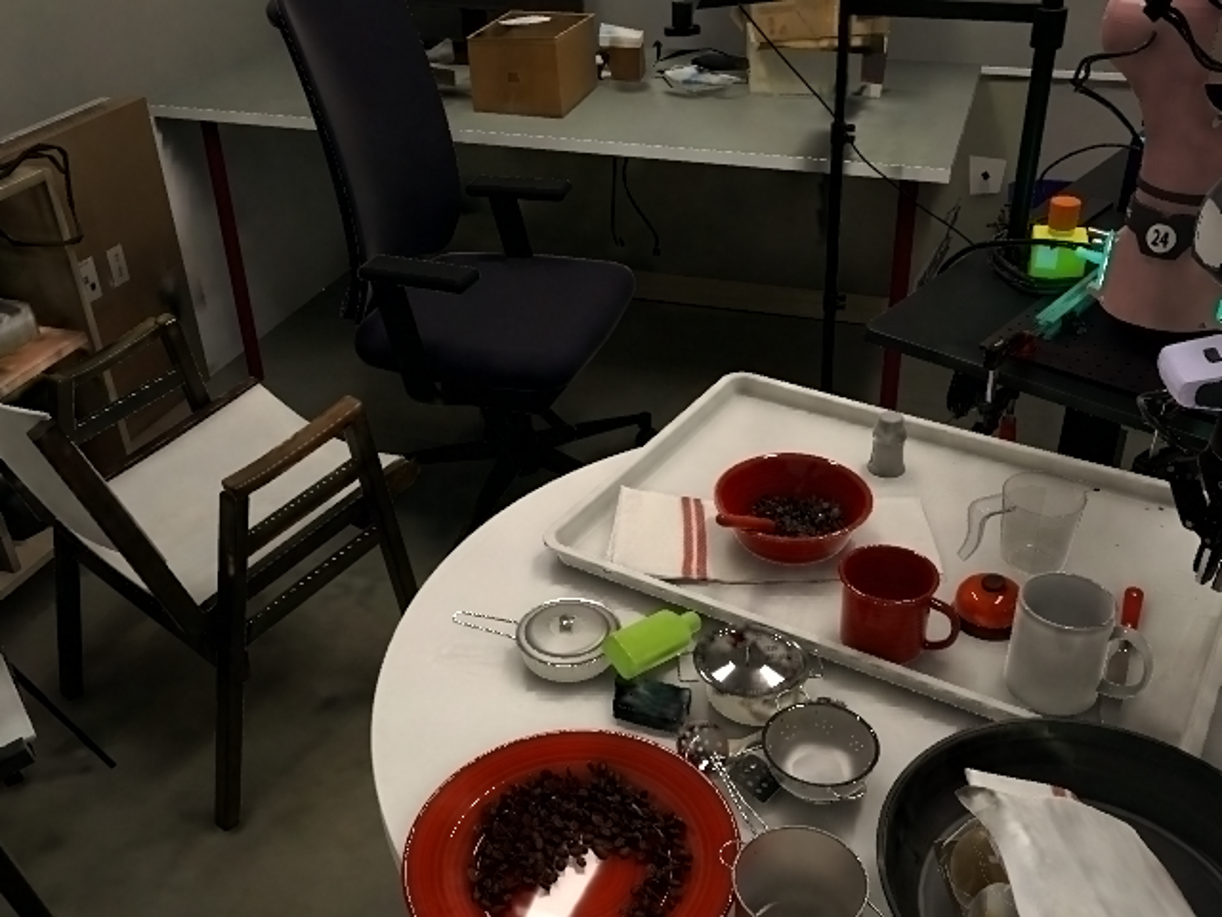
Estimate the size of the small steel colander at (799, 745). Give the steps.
Actual size ~ 9.4 cm
Opposite edges: (761, 730), (870, 772)
Size in pixels = sqrt((870 - 761)**2 + (772 - 730)**2) = 117 px
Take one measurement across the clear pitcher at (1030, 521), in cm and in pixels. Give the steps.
Actual size ~ 10.5 cm
Opposite edges: (968, 506), (1074, 533)
Size in pixels = sqrt((1074 - 968)**2 + (533 - 506)**2) = 109 px
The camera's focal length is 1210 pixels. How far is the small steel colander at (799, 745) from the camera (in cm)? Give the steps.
Distance from the camera = focal length * actual size / size in pixels = 1210 * 9.4 / 117 = 97.2 cm
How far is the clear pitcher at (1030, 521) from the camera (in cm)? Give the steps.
Distance from the camera = focal length * actual size / size in pixels = 1210 * 10.5 / 109 = 116.6 cm
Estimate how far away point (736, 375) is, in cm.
156.4
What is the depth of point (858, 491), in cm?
128.1
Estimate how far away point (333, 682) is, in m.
2.210
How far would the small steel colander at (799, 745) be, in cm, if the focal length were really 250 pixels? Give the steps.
Distance from the camera = focal length * actual size / size in pixels = 250 * 9.4 / 117 = 20.1 cm
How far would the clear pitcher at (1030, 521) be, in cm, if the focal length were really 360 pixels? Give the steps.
Distance from the camera = focal length * actual size / size in pixels = 360 * 10.5 / 109 = 34.7 cm
